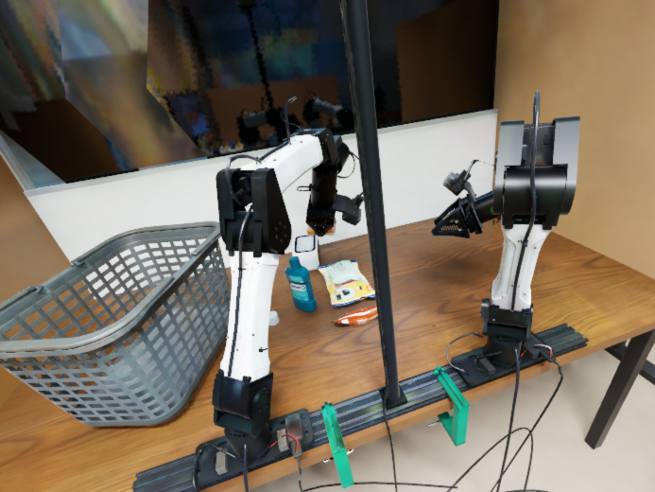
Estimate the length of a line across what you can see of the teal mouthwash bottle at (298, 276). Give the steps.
True span ≈ 16.6 cm
Edge pixels: (293, 256), (307, 312)
Span in the image = √((307 − 293)² + (312 − 256)²) = 58 px
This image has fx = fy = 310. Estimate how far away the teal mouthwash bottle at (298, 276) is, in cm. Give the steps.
Distance = focal length × true span ÷ span in the image = 310 × 16.6 ÷ 58 = 88.7 cm
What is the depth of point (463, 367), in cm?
63.0
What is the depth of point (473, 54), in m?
1.13
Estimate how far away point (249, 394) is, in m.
0.47
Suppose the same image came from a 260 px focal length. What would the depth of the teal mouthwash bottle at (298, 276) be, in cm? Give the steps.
Distance = focal length × true span ÷ span in the image = 260 × 16.6 ÷ 58 = 74.4 cm
